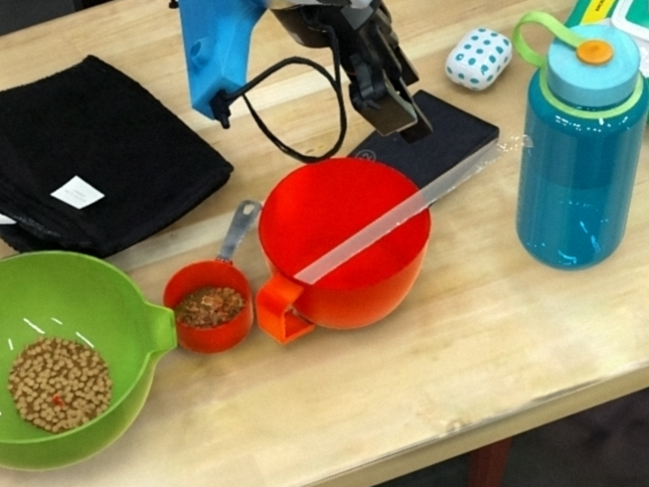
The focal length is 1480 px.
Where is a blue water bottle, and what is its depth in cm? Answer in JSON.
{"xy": [567, 175], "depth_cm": 114.0}
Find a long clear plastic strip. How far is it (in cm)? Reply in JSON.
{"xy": [452, 179], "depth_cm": 116.9}
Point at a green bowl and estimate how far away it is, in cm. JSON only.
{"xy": [65, 304], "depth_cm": 123.5}
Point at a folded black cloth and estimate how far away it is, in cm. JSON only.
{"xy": [51, 188], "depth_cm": 131.7}
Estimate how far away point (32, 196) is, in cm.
130.9
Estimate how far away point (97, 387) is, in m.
1.215
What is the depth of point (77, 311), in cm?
123.5
